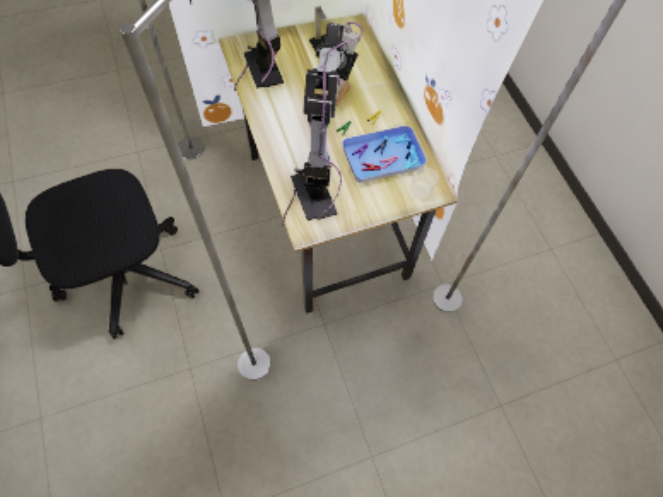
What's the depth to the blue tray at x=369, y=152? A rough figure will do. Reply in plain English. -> The blue tray at x=369, y=152 sits about 2.0 meters away.
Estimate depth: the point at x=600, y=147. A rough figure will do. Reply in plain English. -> Around 2.5 meters.
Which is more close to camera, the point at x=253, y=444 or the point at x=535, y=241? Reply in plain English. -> The point at x=253, y=444 is closest.
